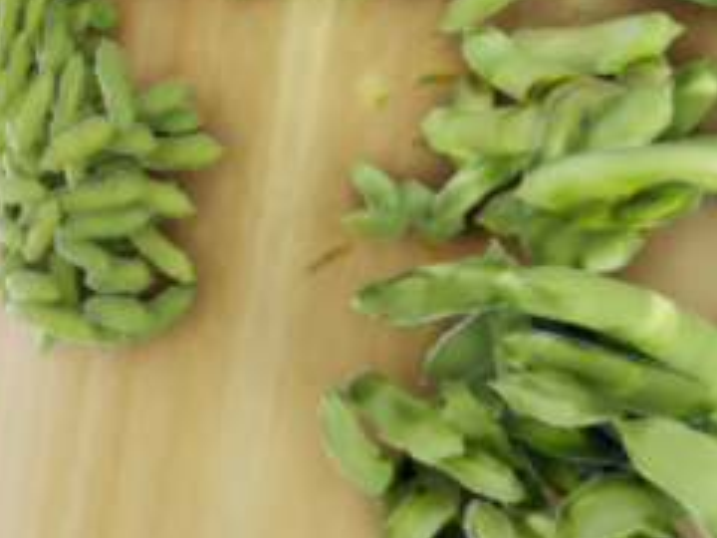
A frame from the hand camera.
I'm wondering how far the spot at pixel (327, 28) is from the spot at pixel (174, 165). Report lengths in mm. 78 millimeters
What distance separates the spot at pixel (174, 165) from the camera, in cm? 25.7 centimeters
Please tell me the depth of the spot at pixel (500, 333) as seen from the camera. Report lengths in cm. 17.0 centimeters
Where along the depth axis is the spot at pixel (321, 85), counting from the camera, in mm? 240 millimeters
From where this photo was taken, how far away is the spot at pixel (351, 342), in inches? 8.8 inches
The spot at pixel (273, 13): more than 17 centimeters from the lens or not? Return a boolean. true
